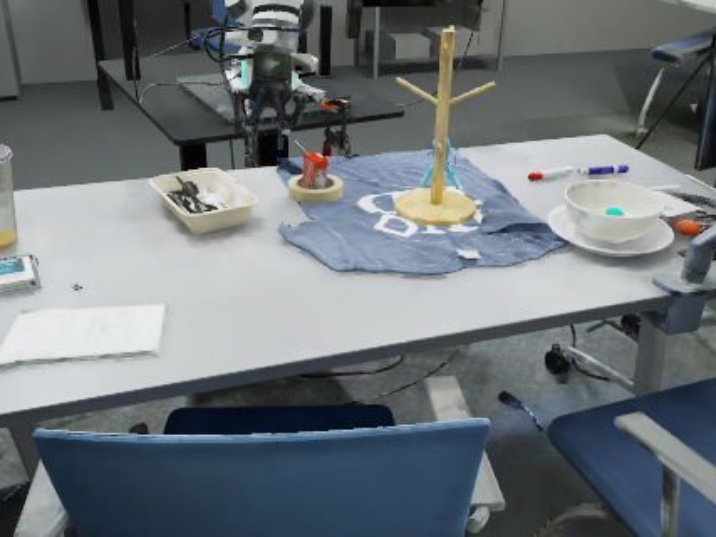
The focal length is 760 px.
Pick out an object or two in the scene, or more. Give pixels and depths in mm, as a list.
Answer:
- wooden mug tree [455,210]: 1497 mm
- white napkin [36,328]: 1107 mm
- white bowl [639,212]: 1456 mm
- beige masking tape roll [295,192]: 1544 mm

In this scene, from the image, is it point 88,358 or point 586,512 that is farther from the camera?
point 586,512

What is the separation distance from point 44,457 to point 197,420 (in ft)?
2.18

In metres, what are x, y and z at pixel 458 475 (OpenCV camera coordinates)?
(0.104, 0.213, 0.786)

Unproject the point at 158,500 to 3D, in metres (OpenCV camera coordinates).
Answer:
(-0.200, 0.232, 0.766)

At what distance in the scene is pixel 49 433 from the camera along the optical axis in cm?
70.1

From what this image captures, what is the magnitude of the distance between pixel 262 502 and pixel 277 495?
0.79 inches

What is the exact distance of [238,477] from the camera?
72.7 cm

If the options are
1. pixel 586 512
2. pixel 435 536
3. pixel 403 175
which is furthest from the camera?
pixel 403 175

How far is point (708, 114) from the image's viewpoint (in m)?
1.26

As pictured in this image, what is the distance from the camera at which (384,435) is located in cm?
70.8

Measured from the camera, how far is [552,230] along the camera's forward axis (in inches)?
56.61

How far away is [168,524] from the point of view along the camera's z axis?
0.81m

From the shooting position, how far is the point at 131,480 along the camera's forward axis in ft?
2.42

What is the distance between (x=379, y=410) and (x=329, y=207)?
0.41 metres

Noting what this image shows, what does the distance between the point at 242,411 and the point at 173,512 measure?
2.060ft

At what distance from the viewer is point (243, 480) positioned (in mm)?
732

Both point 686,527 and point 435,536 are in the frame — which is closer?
point 435,536
